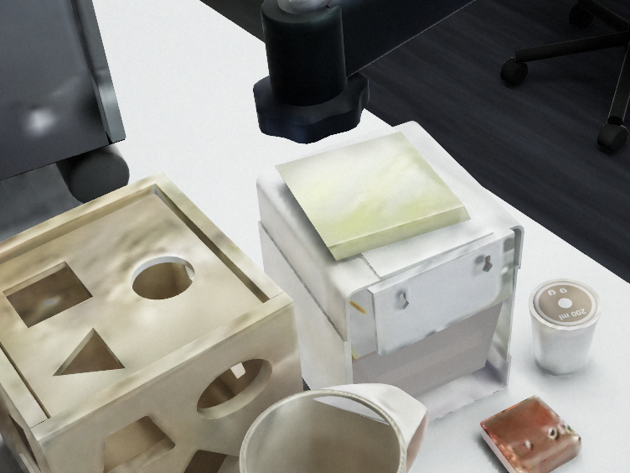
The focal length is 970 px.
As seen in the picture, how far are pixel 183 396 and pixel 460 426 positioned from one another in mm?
199

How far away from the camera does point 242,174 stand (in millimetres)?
809

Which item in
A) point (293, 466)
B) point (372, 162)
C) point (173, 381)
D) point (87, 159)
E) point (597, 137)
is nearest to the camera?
point (173, 381)

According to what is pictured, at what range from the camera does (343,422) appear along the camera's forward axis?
1.679 ft

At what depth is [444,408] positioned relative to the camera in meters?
0.61

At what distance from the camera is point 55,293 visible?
575 mm

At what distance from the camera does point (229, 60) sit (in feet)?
3.10

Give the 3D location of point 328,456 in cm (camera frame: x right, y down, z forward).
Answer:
(0.8, 12.0, 52.9)

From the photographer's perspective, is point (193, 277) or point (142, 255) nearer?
point (142, 255)

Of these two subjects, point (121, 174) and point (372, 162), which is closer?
point (372, 162)

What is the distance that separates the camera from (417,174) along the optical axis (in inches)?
21.62

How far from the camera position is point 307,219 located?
0.54 metres

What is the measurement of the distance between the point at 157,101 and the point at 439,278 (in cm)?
46.2

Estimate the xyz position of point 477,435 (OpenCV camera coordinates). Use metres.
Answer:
(0.101, 0.124, 0.596)

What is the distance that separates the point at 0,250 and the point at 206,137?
0.34m

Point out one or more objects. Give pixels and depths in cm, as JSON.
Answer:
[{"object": "chair", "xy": [608, 134], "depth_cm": 198.6}, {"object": "wooden shape sorter", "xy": [140, 240], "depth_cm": 54.6}, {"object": "small white cup", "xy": [572, 315], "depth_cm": 60.1}]

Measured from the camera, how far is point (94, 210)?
22.01 inches

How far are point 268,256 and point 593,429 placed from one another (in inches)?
9.01
